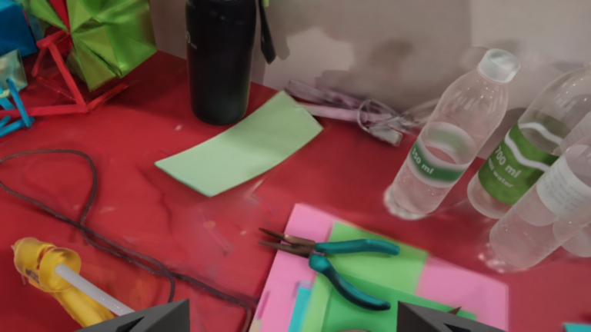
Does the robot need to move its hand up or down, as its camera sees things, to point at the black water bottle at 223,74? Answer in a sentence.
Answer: That's a move up.
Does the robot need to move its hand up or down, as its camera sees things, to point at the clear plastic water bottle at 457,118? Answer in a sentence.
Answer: That's a move up.
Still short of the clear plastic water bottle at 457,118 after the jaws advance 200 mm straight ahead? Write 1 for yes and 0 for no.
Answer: 1
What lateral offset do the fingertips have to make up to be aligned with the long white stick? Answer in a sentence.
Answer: My estimate is 111 mm to the left.
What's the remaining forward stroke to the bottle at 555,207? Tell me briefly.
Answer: 295 mm.
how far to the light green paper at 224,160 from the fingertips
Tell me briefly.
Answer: My estimate: 424 mm.
